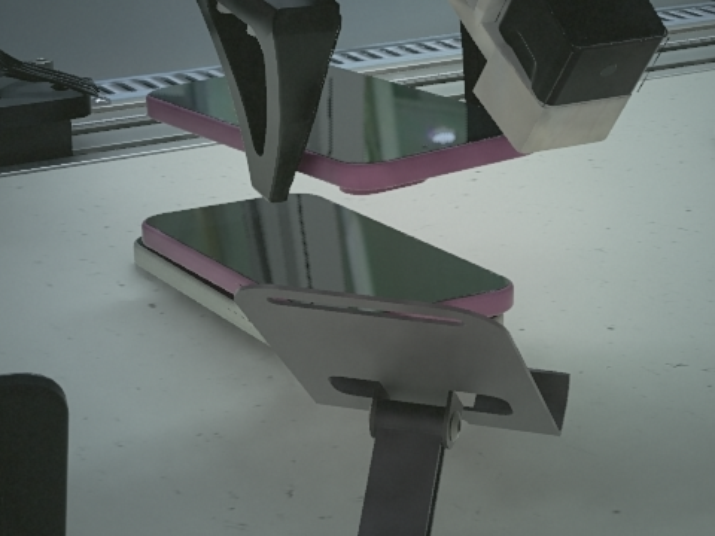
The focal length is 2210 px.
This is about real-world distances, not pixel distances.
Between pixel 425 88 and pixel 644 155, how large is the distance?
145mm

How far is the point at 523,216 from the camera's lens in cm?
83.6

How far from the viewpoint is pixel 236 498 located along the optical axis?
0.597 metres

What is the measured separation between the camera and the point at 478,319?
17.08 inches

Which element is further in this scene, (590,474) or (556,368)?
(556,368)

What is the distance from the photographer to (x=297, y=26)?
617 mm

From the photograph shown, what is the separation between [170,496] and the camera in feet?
1.963

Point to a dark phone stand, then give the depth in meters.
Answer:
[337,356], 0.478 meters

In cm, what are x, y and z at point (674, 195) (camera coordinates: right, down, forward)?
(12.3, -2.8, 86.1)

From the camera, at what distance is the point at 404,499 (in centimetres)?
48.4

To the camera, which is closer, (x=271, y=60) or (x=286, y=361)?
(x=286, y=361)

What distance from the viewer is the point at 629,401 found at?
66.1 cm

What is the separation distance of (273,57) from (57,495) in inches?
11.26

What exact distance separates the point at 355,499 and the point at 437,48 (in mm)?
542

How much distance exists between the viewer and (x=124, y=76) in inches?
41.85

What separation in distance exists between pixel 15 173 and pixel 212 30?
0.251 m

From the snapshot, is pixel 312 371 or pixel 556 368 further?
pixel 556 368

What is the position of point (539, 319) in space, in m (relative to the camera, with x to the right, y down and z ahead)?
(0.060, 0.017, 0.729)
